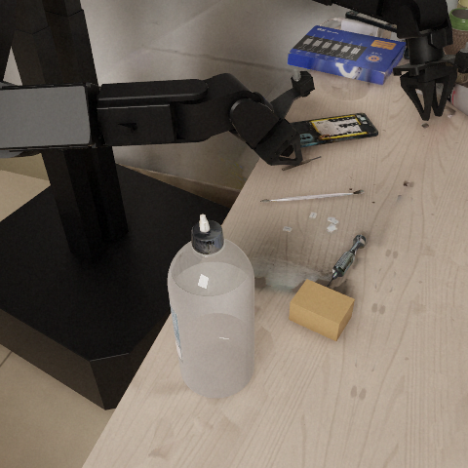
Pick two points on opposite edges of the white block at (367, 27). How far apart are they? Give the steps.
Physical size ≈ 10.1 cm
Edges: (341, 23), (384, 31)
Size in pixels = √((384 − 341)² + (31 − 23)²) = 44 px
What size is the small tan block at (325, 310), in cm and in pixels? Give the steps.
Physical size ≈ 7.4 cm
Edges: (293, 296), (348, 321)
Size in pixels = √((348 − 293)² + (321 − 296)²) = 60 px
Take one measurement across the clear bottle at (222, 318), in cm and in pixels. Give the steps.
Physical size ≈ 8.4 cm
Edges: (172, 318), (254, 318)
Size in pixels = 254 − 172 = 82 px
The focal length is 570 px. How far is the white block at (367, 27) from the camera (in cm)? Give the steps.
Depth = focal length × physical size / size in pixels = 570 × 10.1 / 44 = 130.8 cm
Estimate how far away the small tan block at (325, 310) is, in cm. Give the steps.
Depth = focal length × physical size / size in pixels = 570 × 7.4 / 60 = 70.3 cm
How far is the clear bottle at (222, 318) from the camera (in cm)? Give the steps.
Depth = focal length × physical size / size in pixels = 570 × 8.4 / 82 = 58.4 cm
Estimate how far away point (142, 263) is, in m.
1.49
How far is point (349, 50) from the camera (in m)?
1.22
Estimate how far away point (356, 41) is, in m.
1.25
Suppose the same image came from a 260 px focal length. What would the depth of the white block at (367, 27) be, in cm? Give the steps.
Depth = focal length × physical size / size in pixels = 260 × 10.1 / 44 = 59.7 cm
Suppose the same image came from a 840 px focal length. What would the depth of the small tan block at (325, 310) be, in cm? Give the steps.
Depth = focal length × physical size / size in pixels = 840 × 7.4 / 60 = 103.6 cm
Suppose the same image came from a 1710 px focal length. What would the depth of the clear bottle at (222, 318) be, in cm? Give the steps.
Depth = focal length × physical size / size in pixels = 1710 × 8.4 / 82 = 175.2 cm
